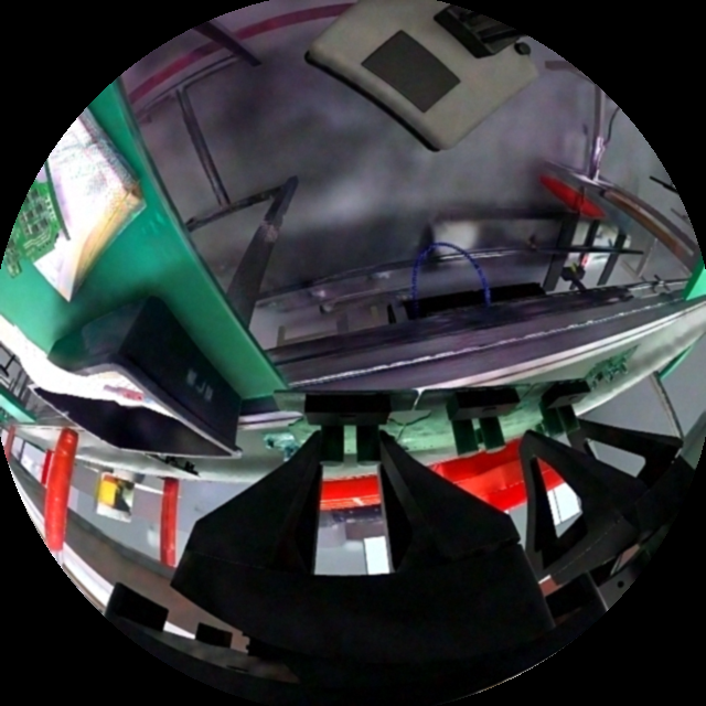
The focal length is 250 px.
Estimate the distance from the camera to the black plastic tray at x=141, y=342. Tell me briefly. Looks like 12.2 centimeters.
For alignment with the black plastic tray at x=141, y=342, how much vertical motion in the tool frame does the gripper need? Tell me briefly. Should be 4.1 centimeters up.
Tell me which way, left or right, the TCP should go for the black plastic tray at x=141, y=342. Tell me briefly. The black plastic tray at x=141, y=342? left.
